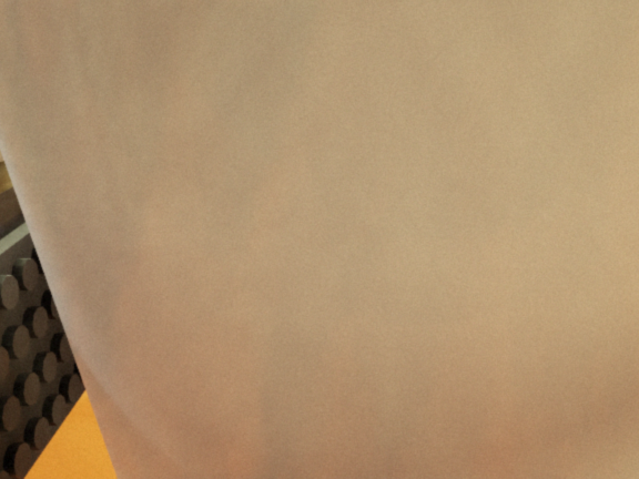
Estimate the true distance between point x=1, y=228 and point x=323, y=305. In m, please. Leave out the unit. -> 0.043
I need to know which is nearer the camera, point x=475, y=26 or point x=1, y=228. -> point x=475, y=26
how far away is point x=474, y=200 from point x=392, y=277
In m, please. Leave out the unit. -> 0.006
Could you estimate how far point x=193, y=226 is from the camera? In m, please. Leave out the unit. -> 0.040
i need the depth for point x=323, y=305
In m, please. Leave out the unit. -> 0.040
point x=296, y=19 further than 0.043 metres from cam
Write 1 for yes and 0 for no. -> 0
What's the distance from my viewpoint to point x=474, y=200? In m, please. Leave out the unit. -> 0.036
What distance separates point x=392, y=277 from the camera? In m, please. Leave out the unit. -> 0.039
